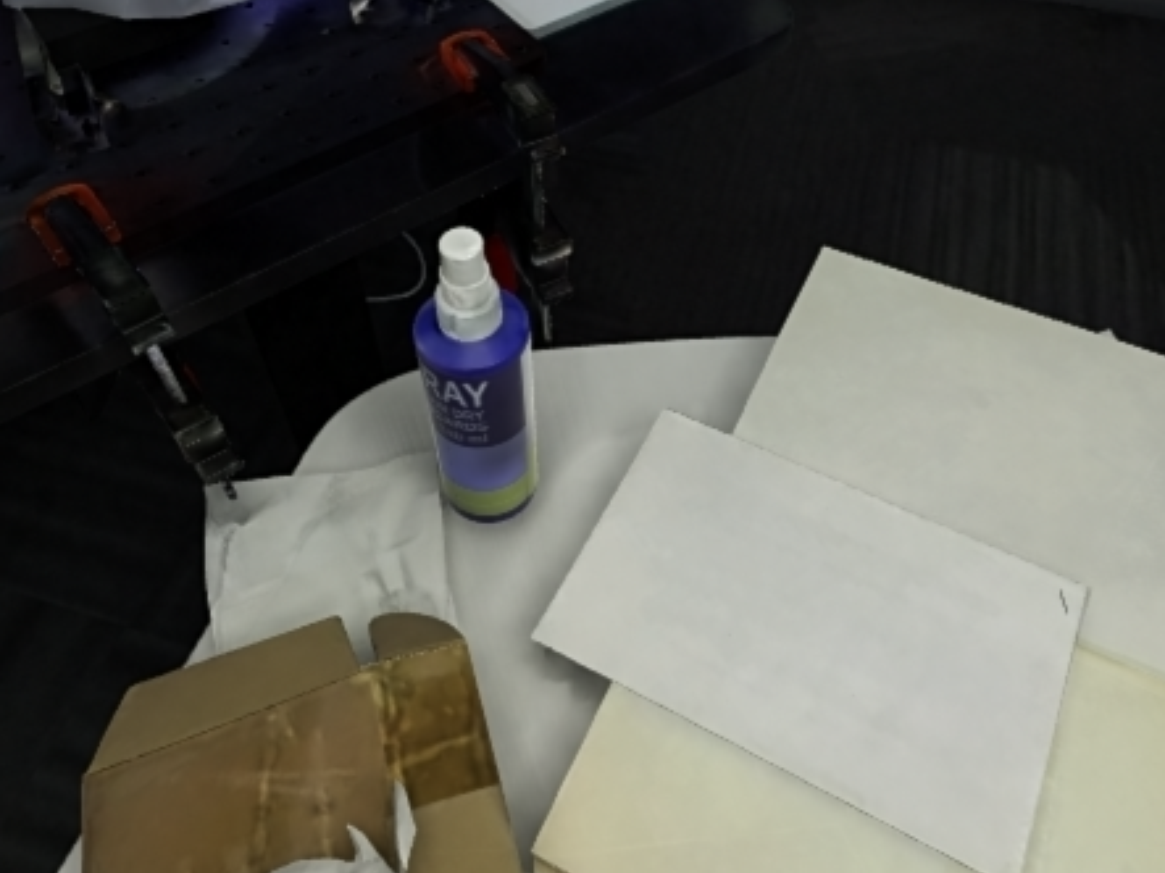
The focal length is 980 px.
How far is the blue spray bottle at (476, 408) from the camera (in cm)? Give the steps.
Actual size ≈ 4.9 cm
Edge pixels: (428, 414), (533, 402)
Size in pixels = √((533 − 428)² + (414 − 402)²) = 106 px
Distance from the camera = focal length × actual size ÷ size in pixels = 980 × 4.9 ÷ 106 = 45.3 cm
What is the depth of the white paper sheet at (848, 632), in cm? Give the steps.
Actual size ≈ 21.5 cm
Edge pixels: (607, 506), (1051, 739)
Size in pixels = √((1051 − 607)² + (739 − 506)²) = 501 px
Distance from the camera = focal length × actual size ÷ size in pixels = 980 × 21.5 ÷ 501 = 42.1 cm
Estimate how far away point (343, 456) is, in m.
0.545
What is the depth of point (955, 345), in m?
0.538
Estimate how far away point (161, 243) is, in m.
0.458
